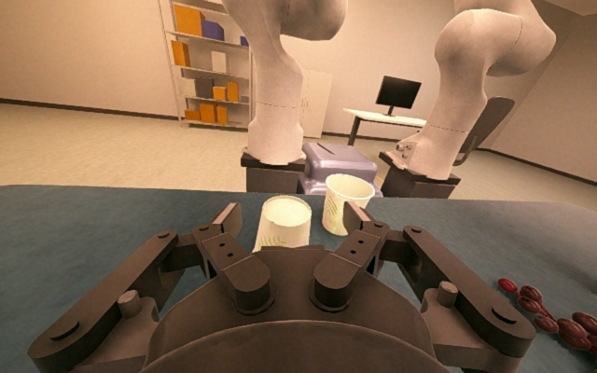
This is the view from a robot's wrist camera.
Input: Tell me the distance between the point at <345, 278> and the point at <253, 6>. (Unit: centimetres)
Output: approx. 44.5cm
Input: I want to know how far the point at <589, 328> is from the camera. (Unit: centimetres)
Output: approx. 18.8cm
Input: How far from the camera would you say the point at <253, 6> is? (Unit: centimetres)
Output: approx. 31.2cm
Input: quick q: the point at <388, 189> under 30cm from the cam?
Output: nope
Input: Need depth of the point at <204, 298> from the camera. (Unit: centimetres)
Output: approx. 5.9cm
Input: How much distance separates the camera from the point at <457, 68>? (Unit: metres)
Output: approx. 0.421m
